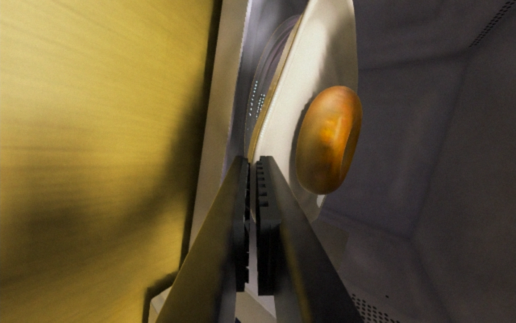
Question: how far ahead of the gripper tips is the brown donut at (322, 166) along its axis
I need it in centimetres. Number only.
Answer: 2.4

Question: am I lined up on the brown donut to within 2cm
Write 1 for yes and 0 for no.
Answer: 0

